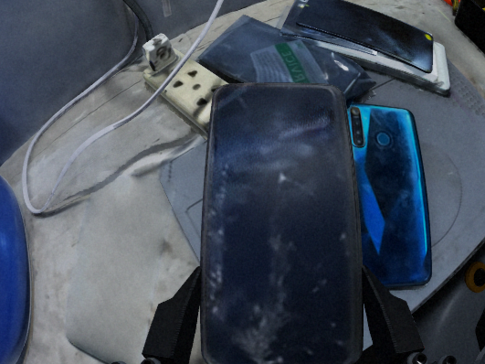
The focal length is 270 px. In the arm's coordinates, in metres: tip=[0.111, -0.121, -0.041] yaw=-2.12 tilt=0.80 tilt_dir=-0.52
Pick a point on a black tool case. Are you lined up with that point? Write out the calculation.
Black tool case: pixel (470, 5)
Going straight down, the gripper lands at: (281, 263)
Error right in the picture ≈ 0.265 m
Error up in the picture ≈ 0.303 m
Picture right, in the arm's axes = (cos(yaw), sin(yaw)) = (cos(-2.12), sin(-2.12)) = (-0.522, -0.853)
Picture up, in the arm's axes = (-sin(yaw), cos(yaw)) = (0.853, -0.522)
Move = error right * picture right + error up * picture up = 0.265 * (-0.522, -0.853) + 0.303 * (0.853, -0.522) = (0.120, -0.384) m
Goal = tip + move = (0.111, -0.121) + (0.120, -0.384) = (0.231, -0.505) m
Distance to move = sqrt(0.120^2 + (-0.384)^2) = 0.402 m
Lined up (within 0.02 m)? 0.402 >= 0.02, so no
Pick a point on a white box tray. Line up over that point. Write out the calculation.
White box tray: pixel (399, 64)
Going straight down, the gripper lands at: (281, 263)
Error right in the picture ≈ 0.124 m
Error up in the picture ≈ 0.186 m
Picture right, in the arm's axes = (cos(yaw), sin(yaw)) = (cos(-2.12), sin(-2.12)) = (-0.522, -0.853)
Picture up, in the arm's axes = (-sin(yaw), cos(yaw)) = (0.853, -0.522)
Move = error right * picture right + error up * picture up = 0.124 * (-0.522, -0.853) + 0.186 * (0.853, -0.522) = (0.094, -0.203) m
Goal = tip + move = (0.111, -0.121) + (0.094, -0.203) = (0.205, -0.324) m
Distance to move = sqrt(0.094^2 + (-0.203)^2) = 0.224 m
Already lined up (within 0.02 m)? 0.224 >= 0.02, so no
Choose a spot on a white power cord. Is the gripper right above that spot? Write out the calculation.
White power cord: pixel (88, 144)
Going straight down, the gripper lands at: (281, 263)
Error right in the picture ≈ -0.156 m
Error up in the picture ≈ 0.084 m
Picture right, in the arm's axes = (cos(yaw), sin(yaw)) = (cos(-2.12), sin(-2.12)) = (-0.522, -0.853)
Picture up, in the arm's axes = (-sin(yaw), cos(yaw)) = (0.853, -0.522)
Move = error right * picture right + error up * picture up = -0.156 * (-0.522, -0.853) + 0.084 * (0.853, -0.522) = (0.153, 0.089) m
Goal = tip + move = (0.111, -0.121) + (0.153, 0.089) = (0.264, -0.032) m
Distance to move = sqrt(0.153^2 + 0.089^2) = 0.177 m
Lined up (within 0.02 m)? 0.177 >= 0.02, so no
